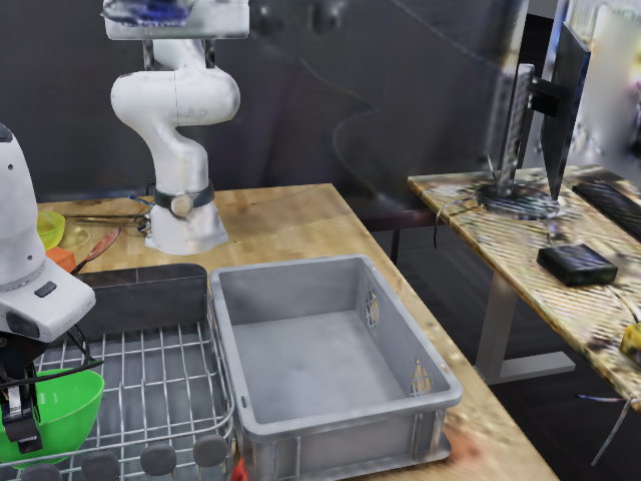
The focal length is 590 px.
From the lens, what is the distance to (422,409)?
2.491ft

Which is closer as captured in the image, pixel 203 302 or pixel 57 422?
pixel 57 422

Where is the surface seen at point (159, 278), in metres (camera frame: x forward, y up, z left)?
(0.975, -0.062, 0.267)

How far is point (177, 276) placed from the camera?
98.3 centimetres

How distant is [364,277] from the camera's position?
1.079 meters

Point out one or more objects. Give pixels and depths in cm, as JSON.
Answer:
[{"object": "brown utensil", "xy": [94, 252], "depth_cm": 93.5}]

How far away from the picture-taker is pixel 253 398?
91.5 centimetres

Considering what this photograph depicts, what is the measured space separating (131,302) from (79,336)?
0.334 feet

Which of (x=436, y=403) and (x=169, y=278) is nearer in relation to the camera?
(x=436, y=403)

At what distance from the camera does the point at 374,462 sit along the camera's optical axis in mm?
804

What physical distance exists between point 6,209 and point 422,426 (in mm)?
581

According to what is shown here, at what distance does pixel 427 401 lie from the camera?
0.761m

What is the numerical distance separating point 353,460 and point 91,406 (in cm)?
34.6

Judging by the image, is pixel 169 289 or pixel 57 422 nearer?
pixel 57 422

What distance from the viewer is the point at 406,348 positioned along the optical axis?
36.21 inches

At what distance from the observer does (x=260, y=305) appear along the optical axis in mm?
1074

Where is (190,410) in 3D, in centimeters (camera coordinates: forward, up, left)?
(81.0, -23.4, 17.9)

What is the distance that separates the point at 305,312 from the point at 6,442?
57.5 centimetres
